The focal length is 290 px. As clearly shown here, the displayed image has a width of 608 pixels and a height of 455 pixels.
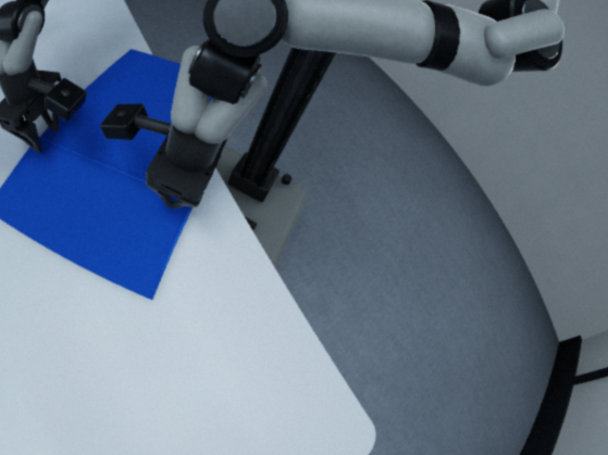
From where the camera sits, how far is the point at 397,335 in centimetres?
135.7

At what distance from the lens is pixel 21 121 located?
229 millimetres

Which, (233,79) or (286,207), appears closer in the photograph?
(233,79)

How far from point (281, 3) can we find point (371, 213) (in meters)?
1.525

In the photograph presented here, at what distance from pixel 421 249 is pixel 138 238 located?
1.650m

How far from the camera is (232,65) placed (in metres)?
0.211

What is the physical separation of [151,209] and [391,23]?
35.4 cm

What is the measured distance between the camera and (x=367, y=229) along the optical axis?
5.135ft

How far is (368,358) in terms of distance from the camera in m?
1.237

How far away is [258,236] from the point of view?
1053mm

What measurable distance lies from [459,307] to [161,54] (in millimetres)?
2564

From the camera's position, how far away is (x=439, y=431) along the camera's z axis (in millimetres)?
1205

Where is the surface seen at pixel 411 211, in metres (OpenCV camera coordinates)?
(0.700, -0.098, 1.799)

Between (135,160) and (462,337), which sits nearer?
(135,160)

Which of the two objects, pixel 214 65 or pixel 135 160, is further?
pixel 135 160

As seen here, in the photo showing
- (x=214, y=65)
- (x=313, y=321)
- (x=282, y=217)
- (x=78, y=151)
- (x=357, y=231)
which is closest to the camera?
(x=214, y=65)

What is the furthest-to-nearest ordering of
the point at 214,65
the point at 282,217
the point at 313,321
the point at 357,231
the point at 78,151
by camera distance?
1. the point at 357,231
2. the point at 313,321
3. the point at 282,217
4. the point at 78,151
5. the point at 214,65

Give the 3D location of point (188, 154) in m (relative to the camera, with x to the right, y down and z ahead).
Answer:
(-0.111, -0.071, 0.261)

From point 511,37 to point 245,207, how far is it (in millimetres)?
1006

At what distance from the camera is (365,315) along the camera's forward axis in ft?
4.370

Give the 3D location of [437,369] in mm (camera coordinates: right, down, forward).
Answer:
(753, 784, 1366)

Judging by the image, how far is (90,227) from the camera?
308 mm

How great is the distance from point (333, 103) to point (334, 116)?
153mm
